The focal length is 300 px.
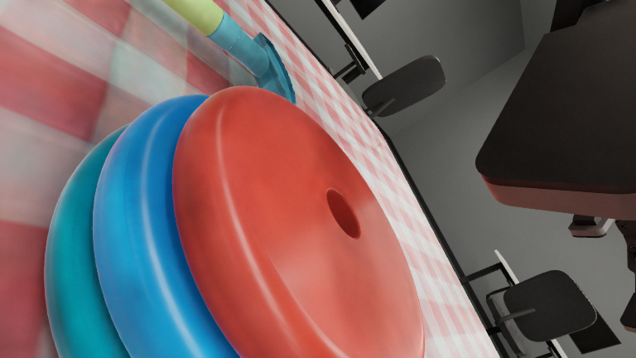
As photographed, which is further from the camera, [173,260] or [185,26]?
[185,26]

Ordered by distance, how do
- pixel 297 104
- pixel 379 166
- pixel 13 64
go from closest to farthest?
pixel 13 64 → pixel 297 104 → pixel 379 166

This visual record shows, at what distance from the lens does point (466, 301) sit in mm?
425

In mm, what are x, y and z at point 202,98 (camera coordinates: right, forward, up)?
(-35, 92, 25)

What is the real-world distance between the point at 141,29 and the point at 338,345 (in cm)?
16.0

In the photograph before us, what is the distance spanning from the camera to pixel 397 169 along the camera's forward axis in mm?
556

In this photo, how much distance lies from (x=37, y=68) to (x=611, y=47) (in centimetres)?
13.6

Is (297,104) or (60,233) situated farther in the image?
(297,104)

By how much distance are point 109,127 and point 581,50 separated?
4.83 inches

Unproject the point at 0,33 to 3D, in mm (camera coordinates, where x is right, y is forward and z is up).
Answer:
(-91, 86, 42)

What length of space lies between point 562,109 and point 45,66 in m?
0.131

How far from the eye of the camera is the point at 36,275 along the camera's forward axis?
6.4 cm

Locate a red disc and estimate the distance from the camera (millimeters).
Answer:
(311,287), 58 millimeters

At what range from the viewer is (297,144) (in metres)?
0.091

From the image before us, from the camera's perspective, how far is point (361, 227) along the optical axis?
3.85 inches

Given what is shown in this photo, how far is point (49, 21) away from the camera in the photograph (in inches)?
4.04

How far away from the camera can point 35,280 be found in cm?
6.3

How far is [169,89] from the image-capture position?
13.6 centimetres

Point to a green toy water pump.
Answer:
[261, 52]
